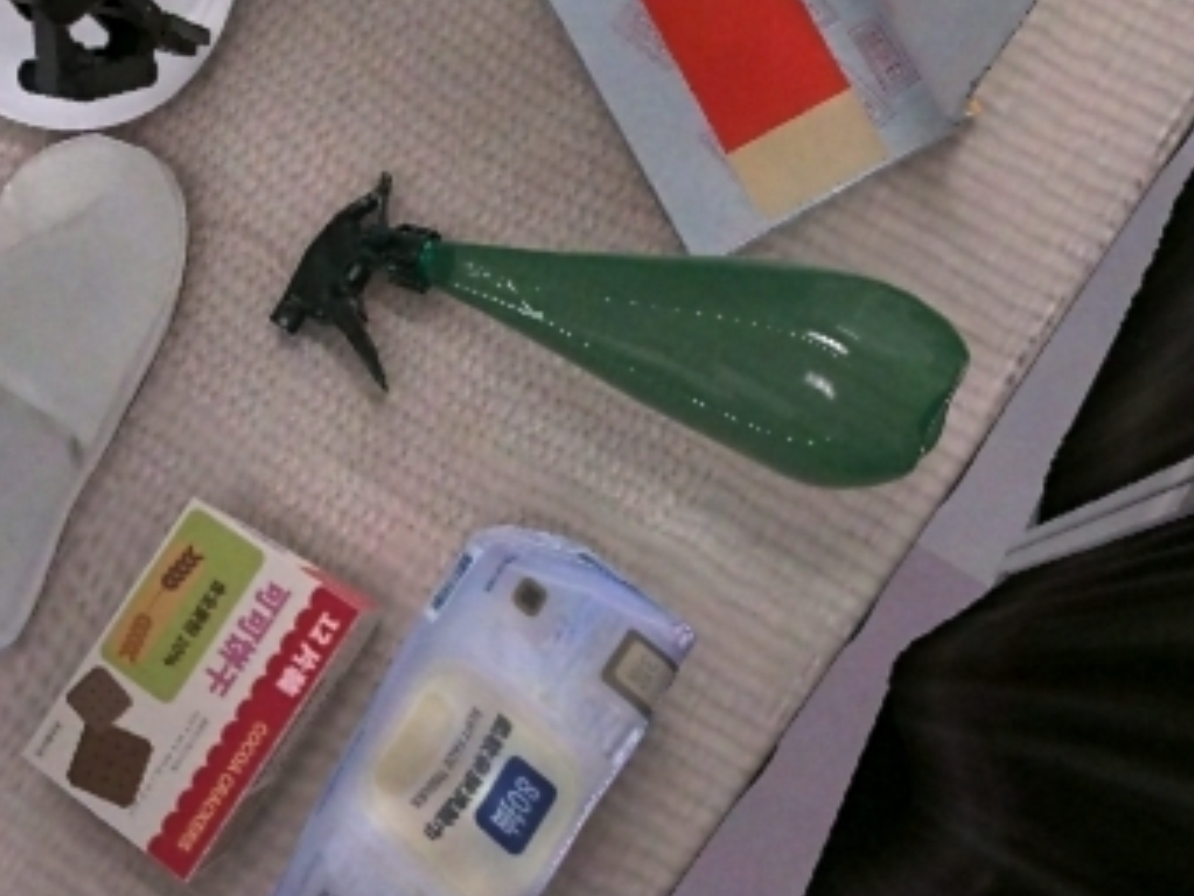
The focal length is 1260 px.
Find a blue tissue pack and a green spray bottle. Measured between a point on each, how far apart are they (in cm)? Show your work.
Blue tissue pack: at (554, 635), depth ≈ 51.1 cm
Green spray bottle: at (838, 351), depth ≈ 51.1 cm
Offset in the image plane ≈ 16.3 cm
Depth offset = 51.1 - 51.1 = 0.0 cm
Distance = sqrt(offset in the image plane^2 + depth offset^2) = sqrt(16.3^2 + 0.0^2) = 16.3 cm
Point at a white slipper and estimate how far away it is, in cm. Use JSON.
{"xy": [64, 292], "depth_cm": 62.8}
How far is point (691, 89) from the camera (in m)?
0.61
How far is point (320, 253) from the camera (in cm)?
61.0
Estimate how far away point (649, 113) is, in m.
0.61
